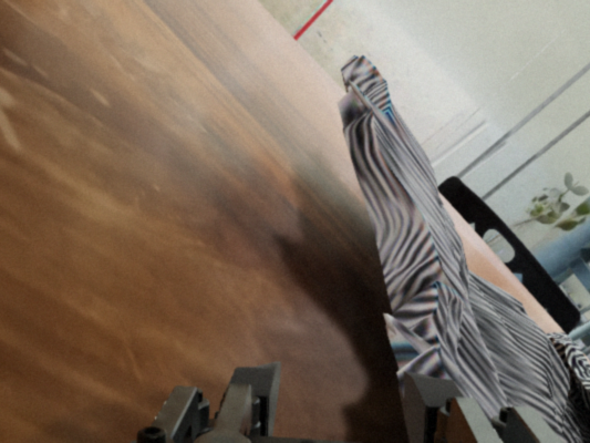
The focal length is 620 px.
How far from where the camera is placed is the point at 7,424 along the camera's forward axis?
0.172 meters

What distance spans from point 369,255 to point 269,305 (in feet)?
0.660

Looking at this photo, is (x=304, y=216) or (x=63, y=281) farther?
(x=304, y=216)

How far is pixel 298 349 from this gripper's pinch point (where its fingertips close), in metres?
0.095

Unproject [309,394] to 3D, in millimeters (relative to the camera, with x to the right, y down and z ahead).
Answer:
(7, 84, 304)

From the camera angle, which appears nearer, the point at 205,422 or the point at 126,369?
the point at 205,422

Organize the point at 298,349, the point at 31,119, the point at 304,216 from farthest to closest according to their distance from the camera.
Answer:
the point at 304,216, the point at 298,349, the point at 31,119

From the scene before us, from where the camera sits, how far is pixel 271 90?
60.3 centimetres

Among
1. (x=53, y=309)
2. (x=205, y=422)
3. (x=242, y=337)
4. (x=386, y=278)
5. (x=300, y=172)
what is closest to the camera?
(x=205, y=422)

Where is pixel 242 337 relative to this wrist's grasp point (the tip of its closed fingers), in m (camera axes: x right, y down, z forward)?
(-0.040, -0.002, 0.060)

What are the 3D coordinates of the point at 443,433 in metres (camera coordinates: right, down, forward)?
(0.038, 0.054, 0.159)

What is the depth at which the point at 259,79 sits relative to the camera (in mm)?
594

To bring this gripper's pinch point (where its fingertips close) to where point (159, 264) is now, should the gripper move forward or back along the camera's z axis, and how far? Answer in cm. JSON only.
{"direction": "forward", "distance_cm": 4.5}

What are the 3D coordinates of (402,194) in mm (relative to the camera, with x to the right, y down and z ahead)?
(60, -15, 352)

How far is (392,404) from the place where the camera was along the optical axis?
14.57 inches

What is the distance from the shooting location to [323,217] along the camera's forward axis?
19.10 inches

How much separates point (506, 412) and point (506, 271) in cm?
89.5

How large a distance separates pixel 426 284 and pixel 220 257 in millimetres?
115

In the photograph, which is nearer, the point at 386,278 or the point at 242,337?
the point at 242,337

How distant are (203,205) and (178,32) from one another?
21.2 cm

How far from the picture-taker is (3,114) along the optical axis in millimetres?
253

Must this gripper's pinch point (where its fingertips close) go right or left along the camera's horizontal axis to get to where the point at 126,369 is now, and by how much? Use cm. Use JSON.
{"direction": "left", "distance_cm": 7.6}

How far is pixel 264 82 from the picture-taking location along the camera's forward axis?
59.8cm

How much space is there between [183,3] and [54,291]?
1.319 ft

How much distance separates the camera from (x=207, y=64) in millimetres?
499

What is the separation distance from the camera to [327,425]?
0.300m

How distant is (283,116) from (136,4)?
6.74 inches
